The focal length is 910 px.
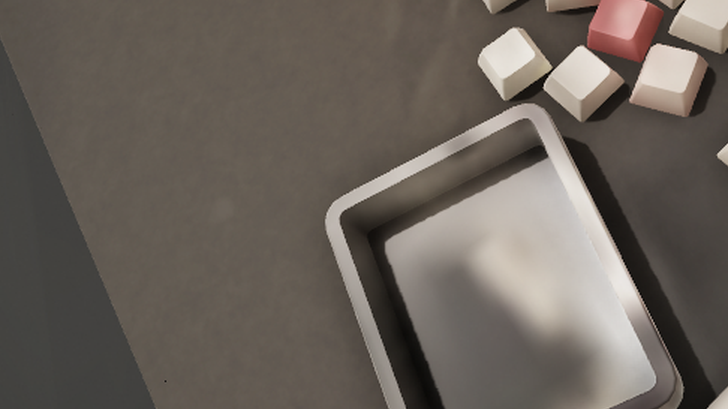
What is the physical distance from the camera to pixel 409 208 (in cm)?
28.6

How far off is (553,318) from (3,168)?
9.09 inches

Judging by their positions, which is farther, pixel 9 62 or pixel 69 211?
pixel 9 62

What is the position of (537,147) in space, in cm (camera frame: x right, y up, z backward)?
(5.3, 1.8, -27.5)

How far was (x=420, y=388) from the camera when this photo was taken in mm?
264

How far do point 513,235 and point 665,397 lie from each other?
70 millimetres

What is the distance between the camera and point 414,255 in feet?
0.92

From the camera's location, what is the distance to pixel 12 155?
0.37 m

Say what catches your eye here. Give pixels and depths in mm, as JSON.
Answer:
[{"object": "keycap", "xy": [583, 86], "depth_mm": 267}, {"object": "small grey tray", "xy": [459, 271], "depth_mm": 273}]

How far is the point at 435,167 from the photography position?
0.881 feet

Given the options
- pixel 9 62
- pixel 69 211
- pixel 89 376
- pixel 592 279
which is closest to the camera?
pixel 592 279

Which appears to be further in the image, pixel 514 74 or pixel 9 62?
pixel 9 62

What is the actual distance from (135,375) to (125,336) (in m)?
0.01

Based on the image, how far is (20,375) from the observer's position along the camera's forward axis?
13.21 inches

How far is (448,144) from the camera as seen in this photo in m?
0.27

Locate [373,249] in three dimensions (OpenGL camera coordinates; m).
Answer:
(0.003, -0.014, -0.287)

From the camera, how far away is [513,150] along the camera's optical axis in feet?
0.90

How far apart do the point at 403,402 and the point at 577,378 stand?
0.161 feet
